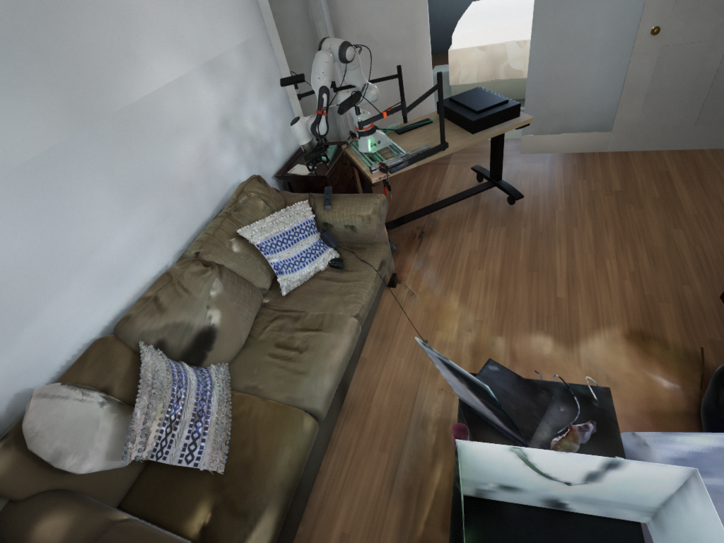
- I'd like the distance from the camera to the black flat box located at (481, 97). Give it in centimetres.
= 255
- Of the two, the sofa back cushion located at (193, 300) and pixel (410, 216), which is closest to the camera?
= sofa back cushion located at (193, 300)
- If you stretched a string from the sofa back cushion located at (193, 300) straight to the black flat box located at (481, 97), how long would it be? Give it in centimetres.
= 225
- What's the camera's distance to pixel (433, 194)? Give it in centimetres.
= 332
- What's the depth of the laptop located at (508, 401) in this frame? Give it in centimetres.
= 141
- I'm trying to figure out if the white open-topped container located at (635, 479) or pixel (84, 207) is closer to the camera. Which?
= white open-topped container located at (635, 479)
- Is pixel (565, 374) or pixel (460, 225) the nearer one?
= pixel (565, 374)
